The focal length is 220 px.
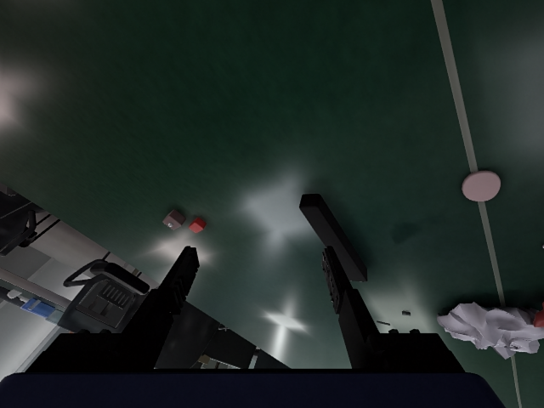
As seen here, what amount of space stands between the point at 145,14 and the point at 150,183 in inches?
6.56

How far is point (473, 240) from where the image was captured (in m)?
0.190

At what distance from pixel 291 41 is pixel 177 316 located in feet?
5.464

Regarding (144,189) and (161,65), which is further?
(144,189)

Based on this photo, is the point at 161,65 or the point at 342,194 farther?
the point at 342,194

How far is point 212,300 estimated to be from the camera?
0.510 metres

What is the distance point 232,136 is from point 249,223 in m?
0.114

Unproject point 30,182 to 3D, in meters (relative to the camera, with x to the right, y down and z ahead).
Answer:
(-0.380, -0.034, 0.339)

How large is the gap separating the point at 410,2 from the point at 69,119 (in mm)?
297

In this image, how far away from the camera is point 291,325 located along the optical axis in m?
0.481

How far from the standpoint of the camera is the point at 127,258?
467mm

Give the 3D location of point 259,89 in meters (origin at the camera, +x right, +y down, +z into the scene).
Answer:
(-0.009, -0.079, 0.150)

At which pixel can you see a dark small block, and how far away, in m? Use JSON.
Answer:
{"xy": [173, 223], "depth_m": 0.283}

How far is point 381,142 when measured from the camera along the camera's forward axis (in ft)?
0.503

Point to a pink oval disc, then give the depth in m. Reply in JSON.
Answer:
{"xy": [471, 186], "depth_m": 0.154}

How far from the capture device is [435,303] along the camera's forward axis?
0.274 m

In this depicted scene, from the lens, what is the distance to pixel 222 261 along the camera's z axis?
0.352 metres

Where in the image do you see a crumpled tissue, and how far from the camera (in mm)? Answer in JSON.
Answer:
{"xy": [505, 332], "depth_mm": 235}

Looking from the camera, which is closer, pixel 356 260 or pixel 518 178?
pixel 518 178

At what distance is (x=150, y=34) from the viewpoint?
145 millimetres

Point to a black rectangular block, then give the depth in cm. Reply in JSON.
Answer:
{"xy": [317, 210], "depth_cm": 19.0}
